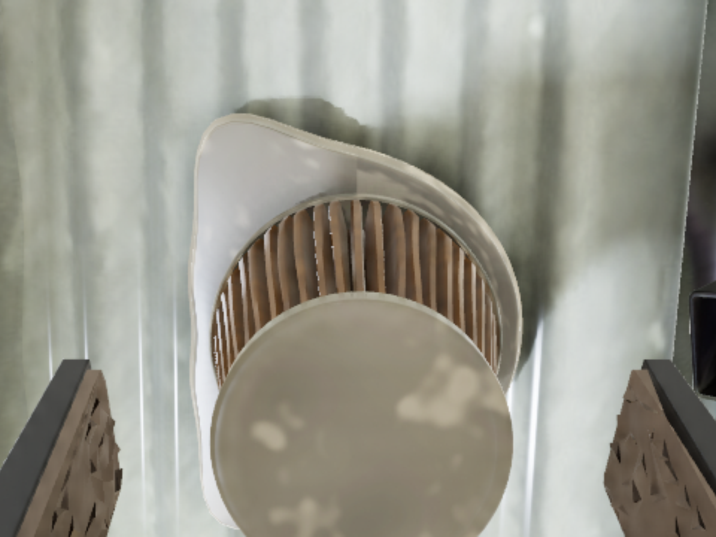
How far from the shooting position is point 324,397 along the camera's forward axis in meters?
0.121

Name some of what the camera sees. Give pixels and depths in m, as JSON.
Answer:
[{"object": "pleated vacuum filter", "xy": [339, 404], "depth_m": 0.121}]

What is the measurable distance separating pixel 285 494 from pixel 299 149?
0.089 metres

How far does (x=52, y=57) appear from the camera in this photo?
0.651 feet

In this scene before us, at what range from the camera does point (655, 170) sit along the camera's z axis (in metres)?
0.208

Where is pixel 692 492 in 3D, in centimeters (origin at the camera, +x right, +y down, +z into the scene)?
(4.2, 2.8, 10.0)

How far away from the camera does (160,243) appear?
20.5 cm

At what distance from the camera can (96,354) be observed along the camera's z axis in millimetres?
208

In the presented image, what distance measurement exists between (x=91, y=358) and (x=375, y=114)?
0.101m

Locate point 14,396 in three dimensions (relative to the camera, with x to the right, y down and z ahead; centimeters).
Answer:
(-9.5, 3.5, 21.0)

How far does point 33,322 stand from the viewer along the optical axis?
0.690 ft

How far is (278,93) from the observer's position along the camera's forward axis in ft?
0.648

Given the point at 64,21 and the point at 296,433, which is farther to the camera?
the point at 64,21

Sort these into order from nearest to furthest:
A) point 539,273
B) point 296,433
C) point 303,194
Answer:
point 296,433 < point 303,194 < point 539,273

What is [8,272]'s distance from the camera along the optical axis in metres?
0.204

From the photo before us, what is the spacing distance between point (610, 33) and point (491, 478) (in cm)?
12.9

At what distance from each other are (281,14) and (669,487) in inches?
5.62
